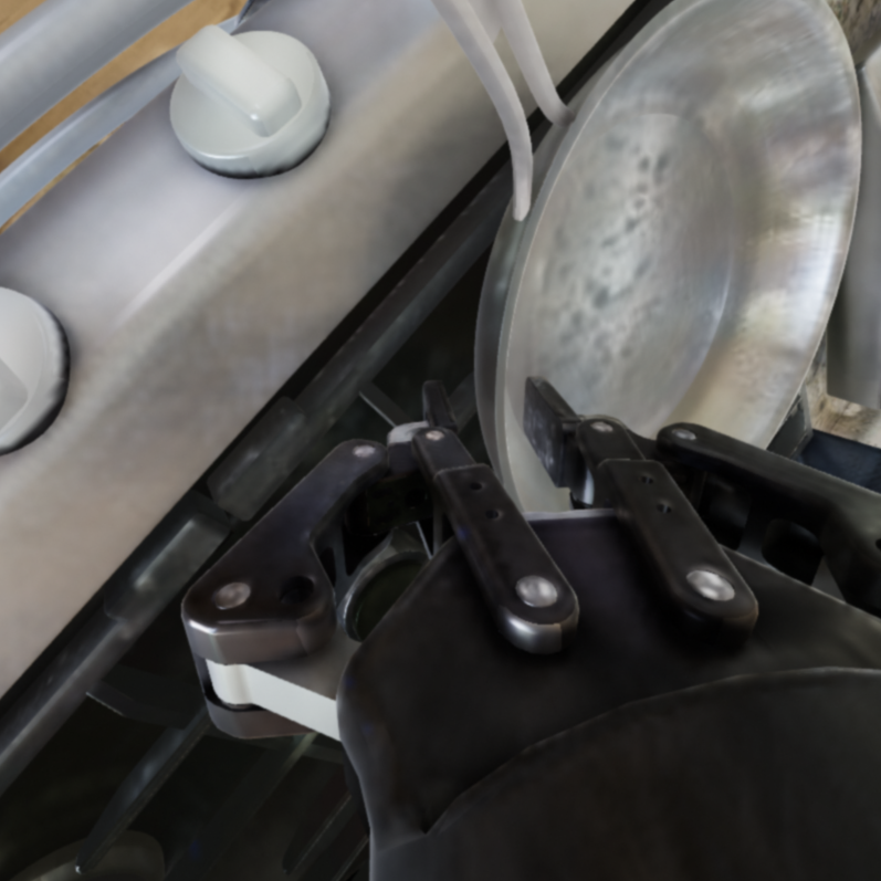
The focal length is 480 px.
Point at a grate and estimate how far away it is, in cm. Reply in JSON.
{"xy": [121, 685], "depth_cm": 18.5}
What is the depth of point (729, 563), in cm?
7.3
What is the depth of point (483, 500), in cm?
9.0
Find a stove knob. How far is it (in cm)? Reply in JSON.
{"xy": [240, 107], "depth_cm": 15.7}
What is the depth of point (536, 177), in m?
0.160
